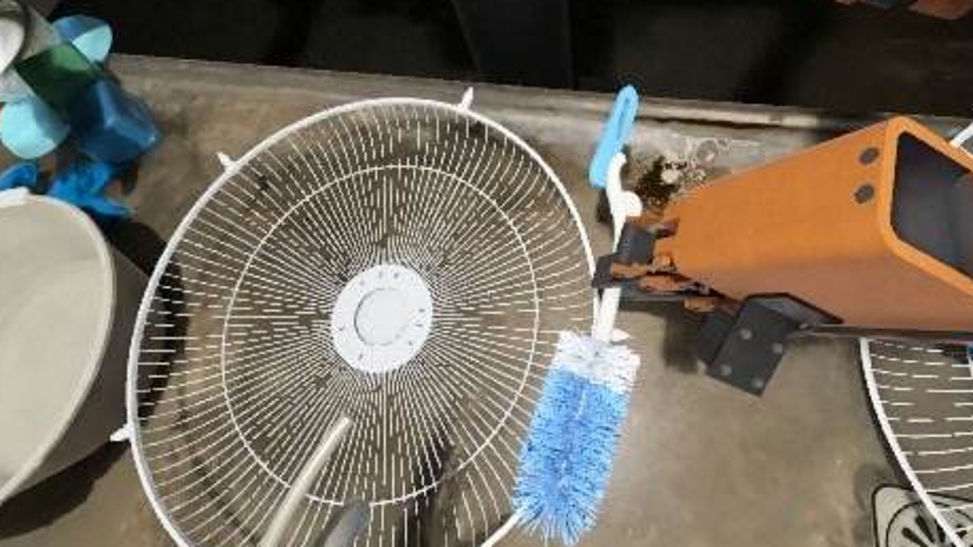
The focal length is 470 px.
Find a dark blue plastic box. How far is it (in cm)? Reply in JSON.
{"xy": [104, 128], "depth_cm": 57.2}
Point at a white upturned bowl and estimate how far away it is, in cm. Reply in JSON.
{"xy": [26, 32], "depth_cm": 61.0}
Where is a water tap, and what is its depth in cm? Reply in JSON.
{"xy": [331, 543], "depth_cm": 18.0}
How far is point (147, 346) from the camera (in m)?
0.470
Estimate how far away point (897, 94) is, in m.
1.443
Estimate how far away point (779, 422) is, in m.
0.386
